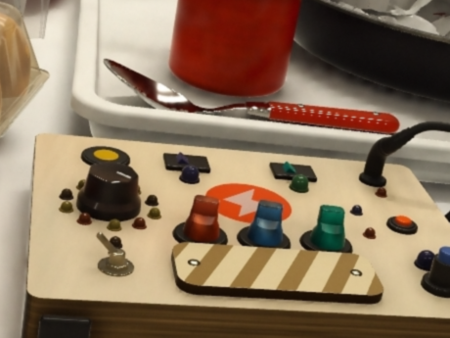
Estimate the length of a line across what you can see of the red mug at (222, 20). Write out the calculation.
Actual size ~ 7.9 cm
Edges: (176, 11), (294, 34)
Size in pixels = sqrt((294 - 176)**2 + (34 - 11)**2) = 120 px
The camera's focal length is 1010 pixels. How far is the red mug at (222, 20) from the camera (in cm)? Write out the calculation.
Distance = focal length * actual size / size in pixels = 1010 * 7.9 / 120 = 66.5 cm
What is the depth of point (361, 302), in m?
0.394
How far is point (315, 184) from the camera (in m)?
0.494
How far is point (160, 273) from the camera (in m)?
0.388
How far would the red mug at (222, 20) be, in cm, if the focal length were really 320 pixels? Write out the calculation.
Distance = focal length * actual size / size in pixels = 320 * 7.9 / 120 = 21.1 cm
